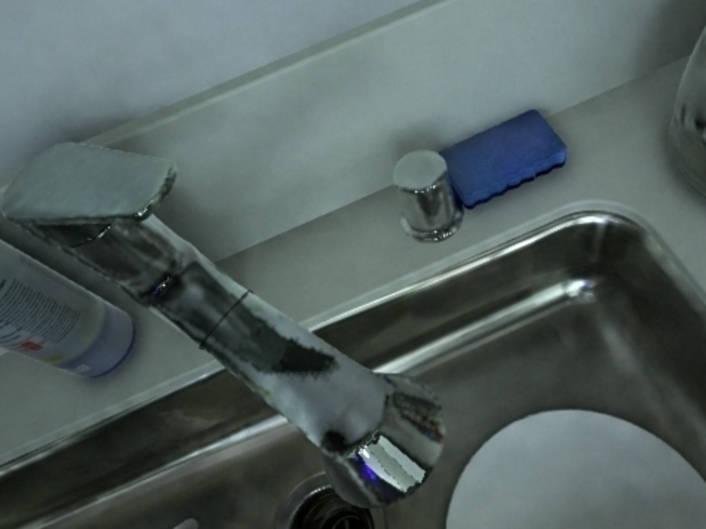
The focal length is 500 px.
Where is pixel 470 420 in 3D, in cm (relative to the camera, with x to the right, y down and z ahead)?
(12.0, 15.5, 48.6)

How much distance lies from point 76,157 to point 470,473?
38.4cm

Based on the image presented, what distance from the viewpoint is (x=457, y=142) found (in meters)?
0.455

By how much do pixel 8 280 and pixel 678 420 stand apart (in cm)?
53.7

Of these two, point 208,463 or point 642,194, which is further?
point 208,463

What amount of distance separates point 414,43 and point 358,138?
88mm

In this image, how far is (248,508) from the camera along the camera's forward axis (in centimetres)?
51.1

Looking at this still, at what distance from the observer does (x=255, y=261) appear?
1.563 ft

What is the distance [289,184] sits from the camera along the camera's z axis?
1.437ft

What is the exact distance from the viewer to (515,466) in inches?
17.38

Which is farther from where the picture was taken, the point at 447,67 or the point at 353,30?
the point at 447,67

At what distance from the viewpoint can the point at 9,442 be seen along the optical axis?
0.457 meters

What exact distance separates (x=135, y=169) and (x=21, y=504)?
42.2 centimetres

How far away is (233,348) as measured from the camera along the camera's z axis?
0.279 metres

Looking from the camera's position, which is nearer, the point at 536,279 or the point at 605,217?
the point at 605,217

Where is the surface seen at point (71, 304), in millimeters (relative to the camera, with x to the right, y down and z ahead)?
(-205, 31, 410)

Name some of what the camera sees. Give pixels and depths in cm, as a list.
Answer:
- tap lever (79, 190): 28.8 cm
- faucet (362, 446): 18.9 cm

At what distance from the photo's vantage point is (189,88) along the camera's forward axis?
0.361 metres
